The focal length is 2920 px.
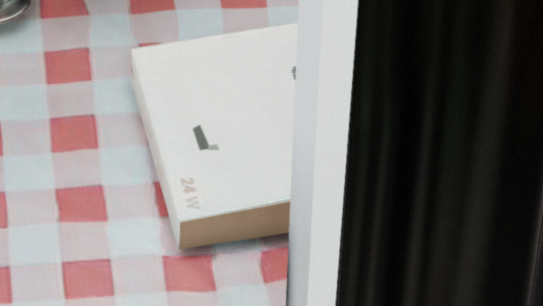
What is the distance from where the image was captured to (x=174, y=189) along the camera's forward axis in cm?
234.5

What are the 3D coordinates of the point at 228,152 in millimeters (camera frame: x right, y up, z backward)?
(-35, 1, -2372)

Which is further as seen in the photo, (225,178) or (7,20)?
(7,20)

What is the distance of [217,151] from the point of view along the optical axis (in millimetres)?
2373

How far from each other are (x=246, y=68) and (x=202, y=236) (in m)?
0.171

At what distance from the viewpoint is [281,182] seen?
2348 mm

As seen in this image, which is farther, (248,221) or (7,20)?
(7,20)

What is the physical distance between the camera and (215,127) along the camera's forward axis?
2.391m

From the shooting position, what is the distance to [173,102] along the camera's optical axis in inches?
94.97

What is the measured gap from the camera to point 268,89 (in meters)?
2.421

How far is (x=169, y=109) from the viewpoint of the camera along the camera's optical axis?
7.896ft

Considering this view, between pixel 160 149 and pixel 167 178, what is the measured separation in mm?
33

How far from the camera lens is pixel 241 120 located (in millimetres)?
2396

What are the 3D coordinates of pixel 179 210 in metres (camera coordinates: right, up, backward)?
(-0.073, -0.046, -2.330)

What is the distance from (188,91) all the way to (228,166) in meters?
0.092

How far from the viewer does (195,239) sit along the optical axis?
2.343m

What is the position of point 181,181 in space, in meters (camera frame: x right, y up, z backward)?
(-0.072, -0.023, -2.352)

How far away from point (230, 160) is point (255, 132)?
0.120 feet

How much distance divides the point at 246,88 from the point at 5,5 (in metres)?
0.246

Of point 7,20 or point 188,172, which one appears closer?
point 188,172

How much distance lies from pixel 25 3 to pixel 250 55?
213 millimetres
